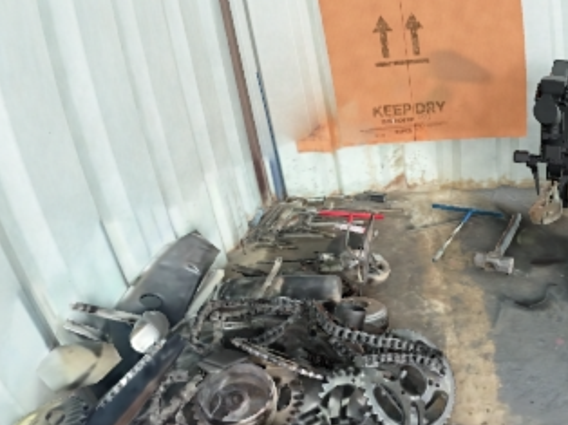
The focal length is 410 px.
Given point (x=82, y=357) and the dark grey metal guard at (x=187, y=252), return the one farther from the camera.
dark grey metal guard at (x=187, y=252)

Who's closer to the camera, point (x=306, y=212) or point (x=138, y=396)?
point (x=138, y=396)

Along the viewing direction, how far away is point (x=357, y=377), in cm? Number only.
50.1

How far is the dark grey metal guard at (x=187, y=252) located from point (x=138, y=396), in cm? Number only.
40.7

Does the camera see point (x=56, y=355) at a greater distance than point (x=357, y=194)?
no

